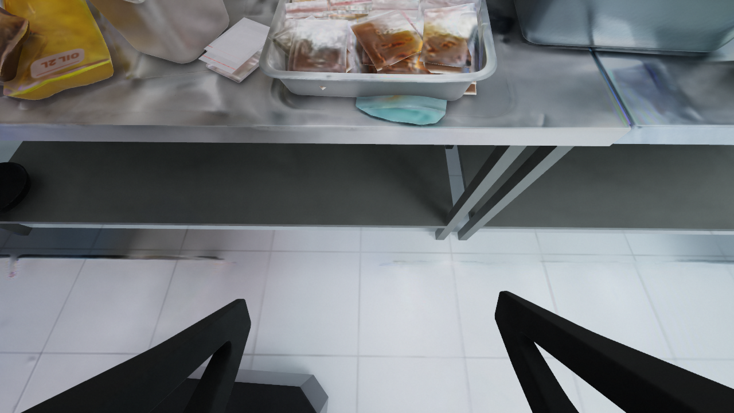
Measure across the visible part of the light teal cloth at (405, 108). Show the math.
Physical size ≈ 13.1 cm
Edges: (356, 102), (445, 113)
Size in the image = sqrt((445 - 356)^2 + (113 - 102)^2) = 90 px
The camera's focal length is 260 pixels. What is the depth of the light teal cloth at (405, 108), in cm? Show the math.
Depth = focal length * physical size / size in the image = 260 * 13.1 / 90 = 37.8 cm
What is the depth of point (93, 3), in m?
0.362
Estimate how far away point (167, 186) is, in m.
1.092
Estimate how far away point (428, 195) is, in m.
1.072
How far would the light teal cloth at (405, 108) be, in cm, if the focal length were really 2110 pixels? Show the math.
Depth = focal length * physical size / size in the image = 2110 * 13.1 / 90 = 307.1 cm
